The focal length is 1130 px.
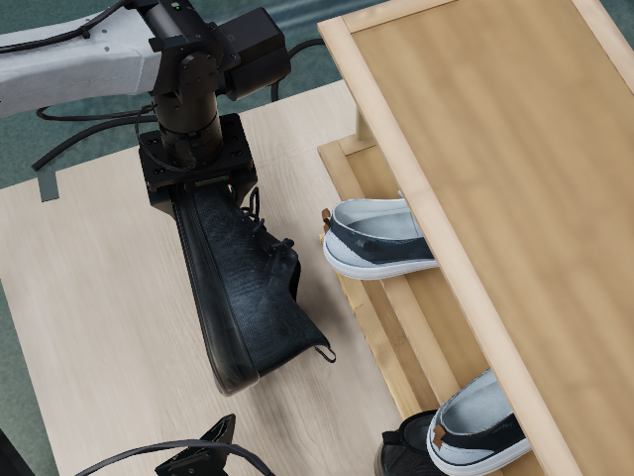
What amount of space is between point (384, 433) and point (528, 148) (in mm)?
306

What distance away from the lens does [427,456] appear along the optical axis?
104.9cm

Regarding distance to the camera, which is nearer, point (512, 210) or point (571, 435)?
point (571, 435)

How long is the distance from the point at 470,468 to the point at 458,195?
0.229 m

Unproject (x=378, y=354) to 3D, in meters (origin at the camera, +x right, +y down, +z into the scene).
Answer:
(0.066, 0.124, 1.204)

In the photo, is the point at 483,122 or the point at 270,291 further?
the point at 270,291

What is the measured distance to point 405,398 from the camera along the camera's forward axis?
3.870 ft

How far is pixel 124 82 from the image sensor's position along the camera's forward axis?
92.7 centimetres

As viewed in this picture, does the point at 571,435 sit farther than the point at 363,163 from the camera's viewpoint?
No

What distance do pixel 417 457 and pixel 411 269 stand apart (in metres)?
0.176

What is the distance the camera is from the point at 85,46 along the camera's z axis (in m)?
0.894

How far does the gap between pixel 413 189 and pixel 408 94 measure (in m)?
0.092

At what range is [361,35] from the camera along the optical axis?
0.953 meters

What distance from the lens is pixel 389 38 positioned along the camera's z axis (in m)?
0.951

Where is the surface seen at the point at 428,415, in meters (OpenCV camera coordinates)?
(0.105, 0.166, 1.065)

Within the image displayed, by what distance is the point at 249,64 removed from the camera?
1024mm

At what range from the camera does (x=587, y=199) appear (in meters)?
0.874

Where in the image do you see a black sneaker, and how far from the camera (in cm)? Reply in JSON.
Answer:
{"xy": [213, 233], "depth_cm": 110.8}
